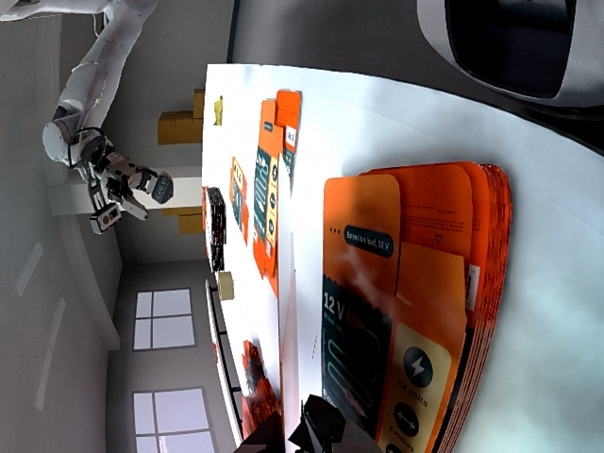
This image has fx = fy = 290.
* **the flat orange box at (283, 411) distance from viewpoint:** 8.7 cm
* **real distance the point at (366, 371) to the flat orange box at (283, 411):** 11.0 cm
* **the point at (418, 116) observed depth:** 15.0 cm
